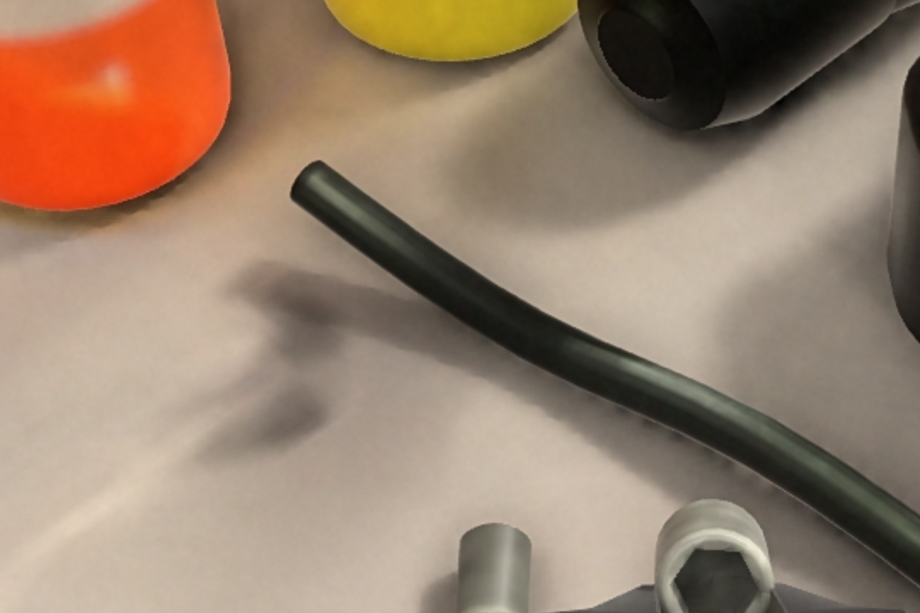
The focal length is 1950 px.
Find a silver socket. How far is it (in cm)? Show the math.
Pixel: (716, 554)
Endpoints: (654, 572), (773, 572)
Size in pixels = 773 - 654 = 119 px
Physical size ≈ 1.4 cm
Distance from the camera = focal length · physical size / size in pixels = 1950 · 1.4 / 119 = 22.9 cm
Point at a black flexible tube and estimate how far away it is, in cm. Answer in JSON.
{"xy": [571, 356], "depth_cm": 27.7}
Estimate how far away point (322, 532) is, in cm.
26.5
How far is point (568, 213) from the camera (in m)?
0.308
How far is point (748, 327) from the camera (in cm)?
29.0
